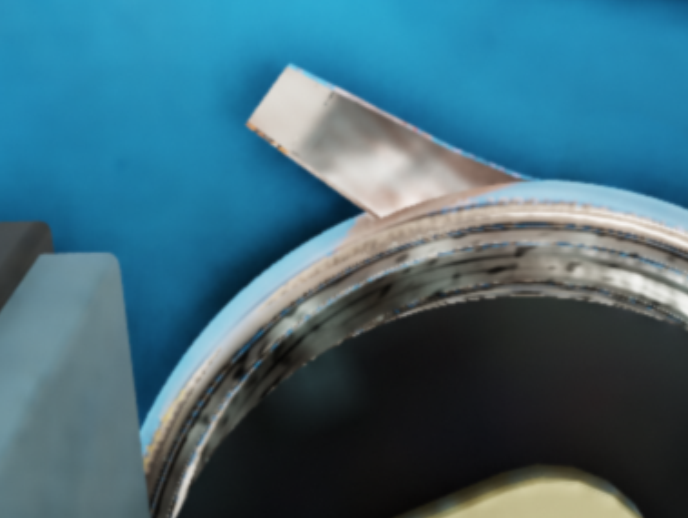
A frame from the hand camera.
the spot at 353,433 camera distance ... 68 mm
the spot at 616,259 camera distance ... 82 mm
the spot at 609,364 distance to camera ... 67 mm
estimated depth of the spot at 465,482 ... 67 mm
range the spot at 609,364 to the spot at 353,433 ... 11 mm
